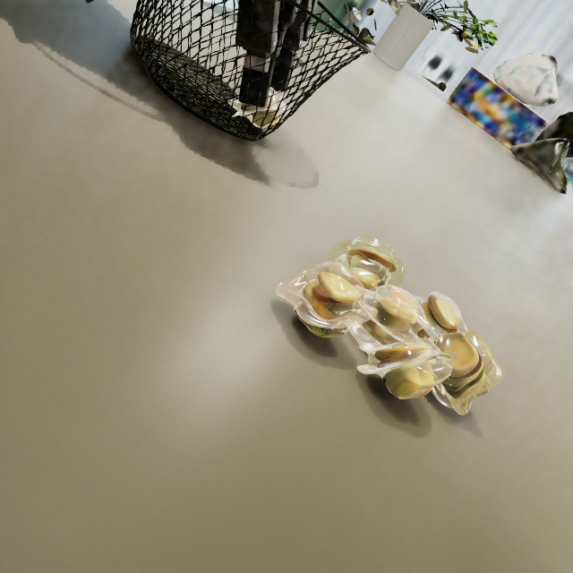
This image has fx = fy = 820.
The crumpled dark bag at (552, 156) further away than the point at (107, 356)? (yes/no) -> Yes.
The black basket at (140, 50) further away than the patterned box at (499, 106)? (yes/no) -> No.
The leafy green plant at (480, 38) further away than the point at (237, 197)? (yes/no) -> Yes.
